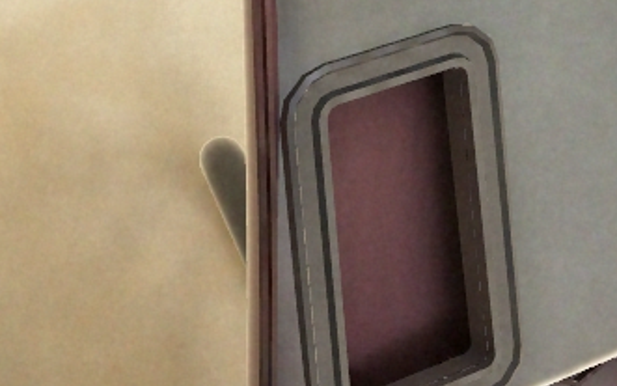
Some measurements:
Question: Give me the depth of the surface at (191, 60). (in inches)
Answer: 18.9 inches

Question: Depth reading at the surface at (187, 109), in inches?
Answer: 19.1 inches

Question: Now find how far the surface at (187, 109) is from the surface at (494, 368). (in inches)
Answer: 11.7 inches

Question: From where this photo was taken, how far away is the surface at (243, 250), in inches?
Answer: 15.7 inches

